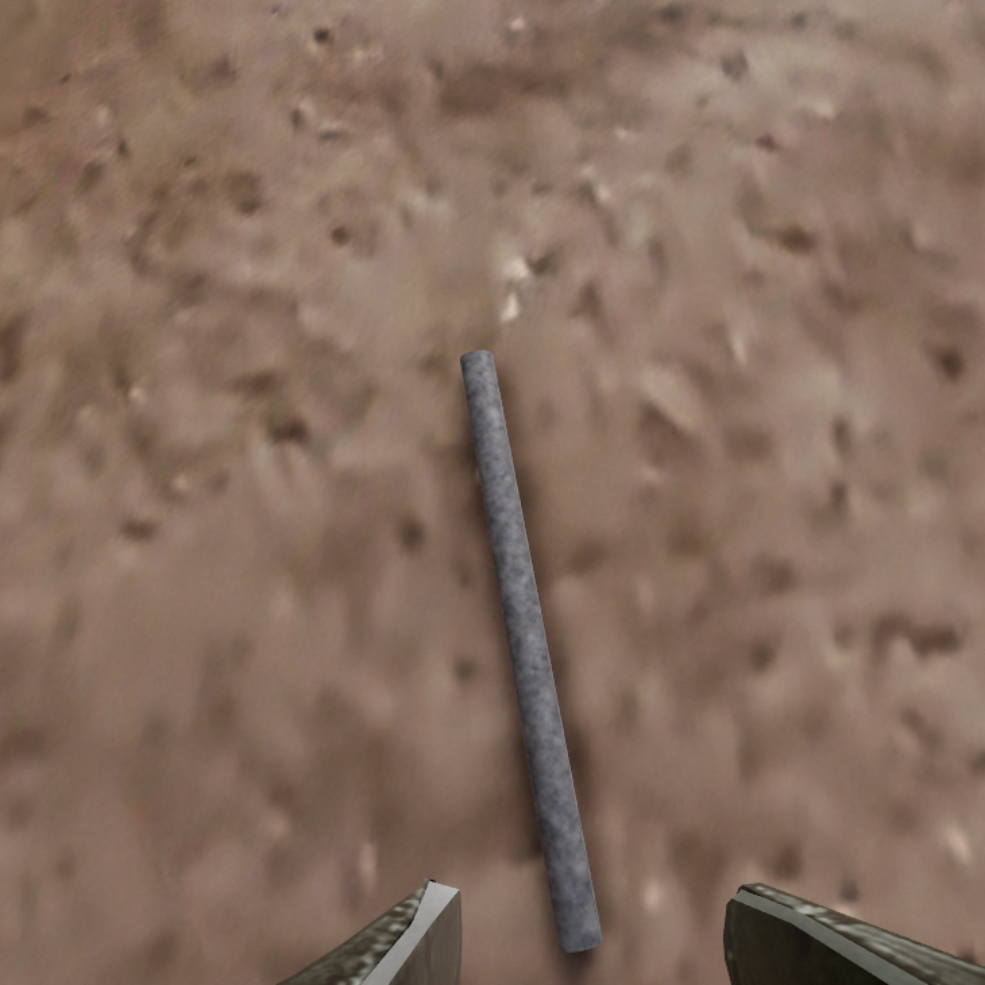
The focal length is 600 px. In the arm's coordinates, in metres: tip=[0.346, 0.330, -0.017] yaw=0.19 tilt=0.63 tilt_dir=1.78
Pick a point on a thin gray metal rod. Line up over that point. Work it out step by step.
Thin gray metal rod: pixel (557, 852)
Going straight down, the gripper lands at: (563, 800)
Gap right in the picture ≈ -0.002 m
Gap up in the picture ≈ -0.011 m
Picture right, in the arm's axes = (cos(yaw), sin(yaw)) = (cos(0.19), sin(0.19)) = (0.982, 0.189)
Picture up, in the arm's axes = (-sin(yaw), cos(yaw)) = (-0.189, 0.982)
Move = gap right · picture right + gap up · picture up = -0.002 · (0.982, 0.189) + (-0.011) · (-0.189, 0.982) = (0.000, -0.011) m
New position = tip + move = (0.346, 0.330) + (0.000, -0.011) = (0.346, 0.319) m
Distance to move = √(0.000² + (-0.011)²) = 0.011 m
Lined up before the move (within 0.02 m)? 0.011 < 0.02, so yes
